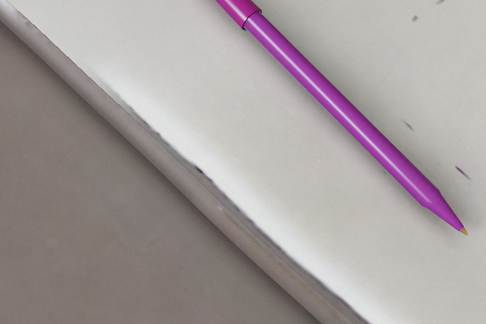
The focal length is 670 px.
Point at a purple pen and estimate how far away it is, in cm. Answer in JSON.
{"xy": [291, 60], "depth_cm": 25.5}
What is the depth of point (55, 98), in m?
0.225
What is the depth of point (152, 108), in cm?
22.3
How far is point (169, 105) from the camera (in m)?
0.227
